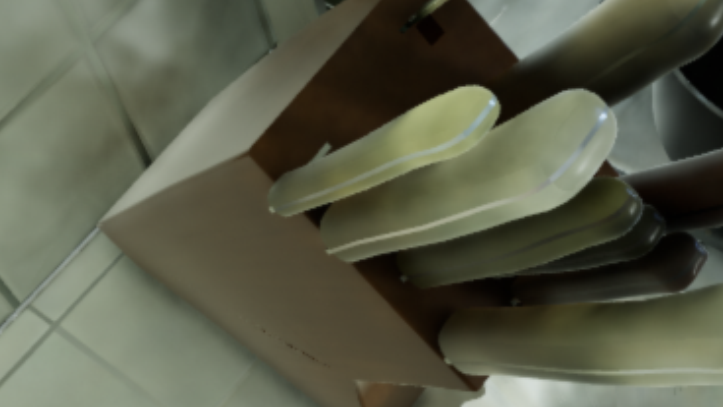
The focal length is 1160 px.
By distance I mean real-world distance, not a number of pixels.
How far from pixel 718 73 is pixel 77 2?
0.336m

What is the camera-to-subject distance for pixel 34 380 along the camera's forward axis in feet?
2.009

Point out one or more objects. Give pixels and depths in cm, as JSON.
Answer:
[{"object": "knife", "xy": [696, 325], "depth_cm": 28.4}]

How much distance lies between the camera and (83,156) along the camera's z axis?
627 mm

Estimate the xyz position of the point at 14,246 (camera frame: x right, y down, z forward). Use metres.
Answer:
(-0.186, 0.023, 0.615)

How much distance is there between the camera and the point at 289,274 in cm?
44.8

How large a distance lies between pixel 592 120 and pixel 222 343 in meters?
0.361

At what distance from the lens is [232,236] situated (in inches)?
18.29

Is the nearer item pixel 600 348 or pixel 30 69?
pixel 600 348

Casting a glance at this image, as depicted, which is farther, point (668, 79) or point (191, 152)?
point (668, 79)

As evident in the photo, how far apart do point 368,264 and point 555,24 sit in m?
0.367

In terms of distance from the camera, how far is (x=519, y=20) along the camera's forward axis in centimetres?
71.6

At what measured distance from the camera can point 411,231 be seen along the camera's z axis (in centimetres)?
33.2

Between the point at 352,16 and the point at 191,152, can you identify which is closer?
the point at 352,16

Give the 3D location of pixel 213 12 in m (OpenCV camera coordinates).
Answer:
(-0.085, -0.109, 0.659)

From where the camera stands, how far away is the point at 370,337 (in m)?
0.436

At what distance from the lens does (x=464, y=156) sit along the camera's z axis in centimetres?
30.9

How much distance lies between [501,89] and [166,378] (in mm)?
288
